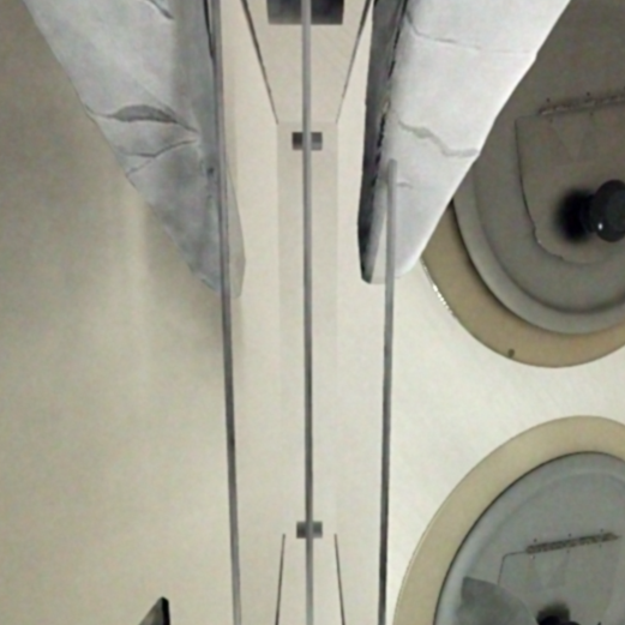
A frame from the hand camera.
Query: distance camera the sign near (271, 12)
(Unit: mm)
Result: That's 48 mm.
Query: Checking: how far is the sign near (271, 12) from pixel (587, 325) in mm?
Result: Somewhere around 347 mm.
Query: what's the real distance pixel (214, 204) to pixel (569, 366)
(Unit: mm)
Result: About 354 mm.
Query: What's the as-the-crow-flies distance from pixel (545, 593) to pixel (310, 329) in mm?
Result: approx 427 mm
Query: Relative to the camera, is pixel (569, 366) farther off than pixel (397, 402)? True or false?
Result: true
Query: Camera-to-pixel (173, 490) range in mm?
Result: The depth is 247 mm.
Query: Check whether the distance from the camera to pixel (545, 593) is below 540 mm. True or false?
Result: true
Query: Looking at this photo, what's the depth of pixel (214, 204) in mm?
Result: I'd say 58 mm.
